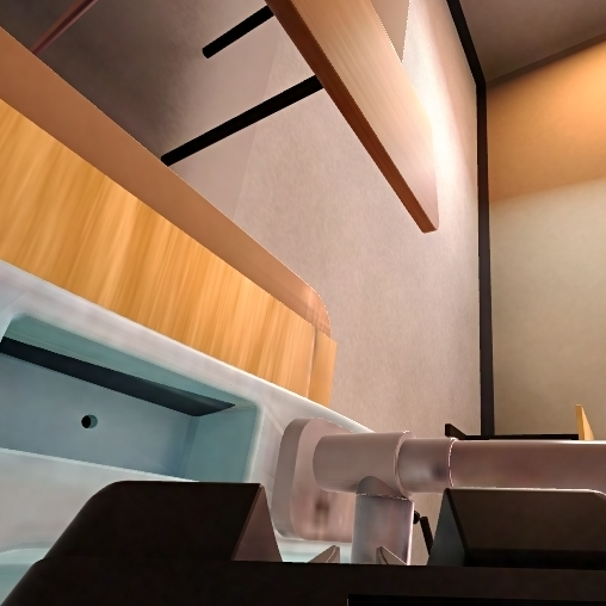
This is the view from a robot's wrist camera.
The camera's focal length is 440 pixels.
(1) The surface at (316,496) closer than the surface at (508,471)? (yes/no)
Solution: no
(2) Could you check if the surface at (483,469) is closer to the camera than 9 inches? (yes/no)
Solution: yes
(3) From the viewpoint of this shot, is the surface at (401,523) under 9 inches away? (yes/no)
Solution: yes
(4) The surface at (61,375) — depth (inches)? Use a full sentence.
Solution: The distance from the camera to the surface at (61,375) is 6.5 inches.
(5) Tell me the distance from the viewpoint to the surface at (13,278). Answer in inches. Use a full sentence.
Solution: From the viewpoint of this photo, the surface at (13,278) is 4.9 inches away.
